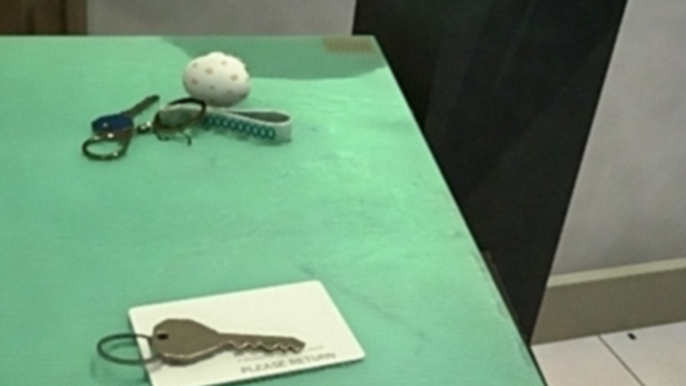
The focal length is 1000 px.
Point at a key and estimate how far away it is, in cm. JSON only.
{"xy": [246, 344], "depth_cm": 39.2}
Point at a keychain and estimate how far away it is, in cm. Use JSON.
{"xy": [206, 87], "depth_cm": 55.7}
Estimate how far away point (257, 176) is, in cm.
51.9
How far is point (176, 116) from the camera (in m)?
0.562
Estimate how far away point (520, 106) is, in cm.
71.0
